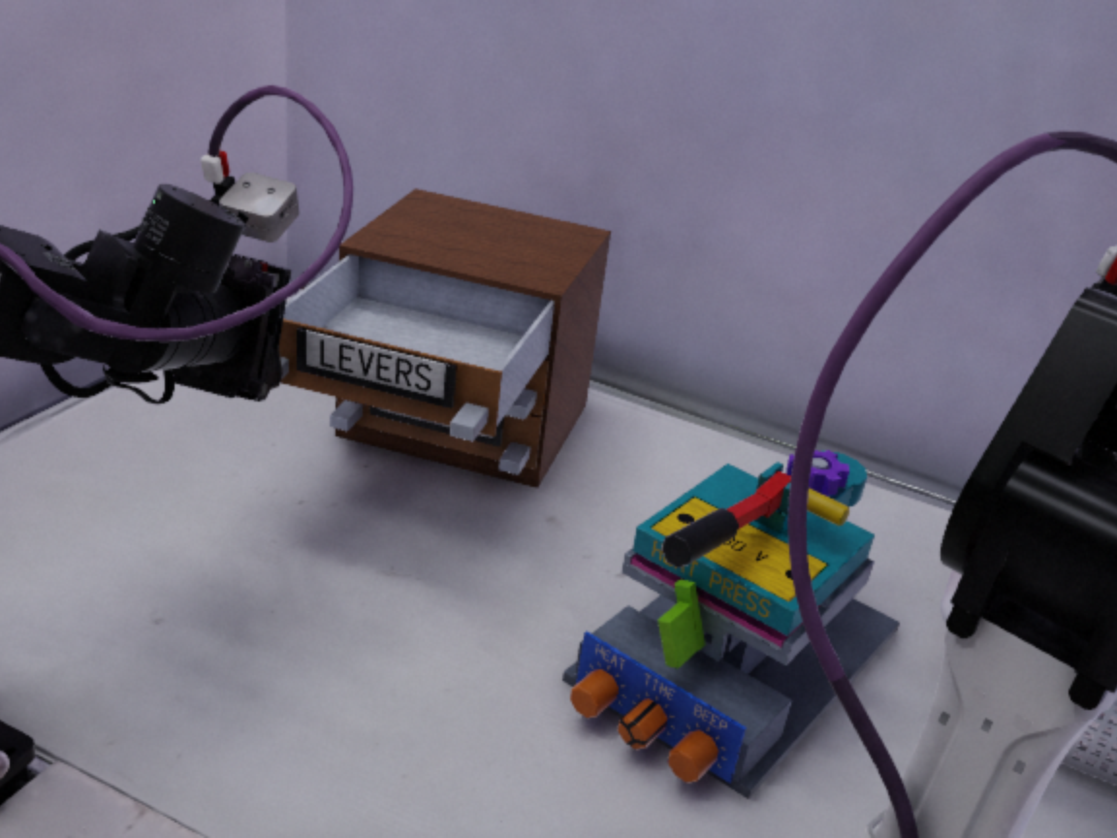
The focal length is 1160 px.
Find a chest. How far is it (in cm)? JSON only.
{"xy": [516, 322], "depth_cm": 107.7}
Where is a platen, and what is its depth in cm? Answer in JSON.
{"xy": [763, 635], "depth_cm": 81.6}
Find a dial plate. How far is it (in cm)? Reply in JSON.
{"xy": [716, 724], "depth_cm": 81.3}
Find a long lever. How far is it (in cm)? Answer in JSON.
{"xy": [701, 530], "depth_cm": 76.7}
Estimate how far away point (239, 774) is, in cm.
78.6
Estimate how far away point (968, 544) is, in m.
0.449
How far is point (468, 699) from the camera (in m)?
0.875
